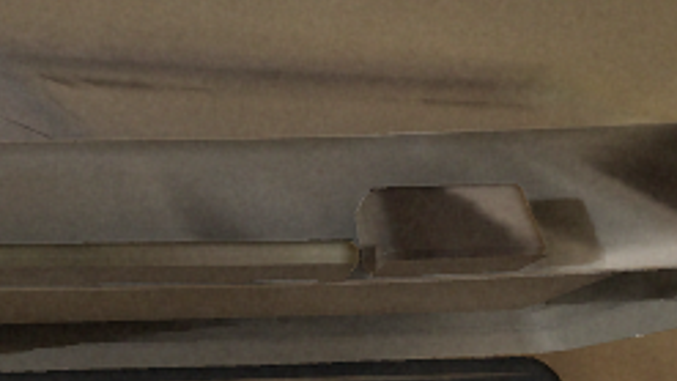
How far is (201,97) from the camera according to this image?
0.753 ft

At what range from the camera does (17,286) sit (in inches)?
2.18

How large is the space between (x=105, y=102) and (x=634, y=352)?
15.01 inches

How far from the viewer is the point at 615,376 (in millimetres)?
332

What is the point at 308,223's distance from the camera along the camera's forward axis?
71mm

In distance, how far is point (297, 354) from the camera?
189 mm

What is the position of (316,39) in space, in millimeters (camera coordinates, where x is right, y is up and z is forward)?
(-15, 70, 194)

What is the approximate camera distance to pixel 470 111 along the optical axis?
0.263 metres

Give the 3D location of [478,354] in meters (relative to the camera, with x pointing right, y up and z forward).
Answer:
(0.053, -0.070, 0.207)

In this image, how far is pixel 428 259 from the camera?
0.062m

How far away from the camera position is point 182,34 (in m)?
0.181

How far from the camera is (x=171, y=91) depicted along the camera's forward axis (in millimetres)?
222

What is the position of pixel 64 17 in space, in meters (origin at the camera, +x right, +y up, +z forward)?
(-0.124, 0.077, 0.163)
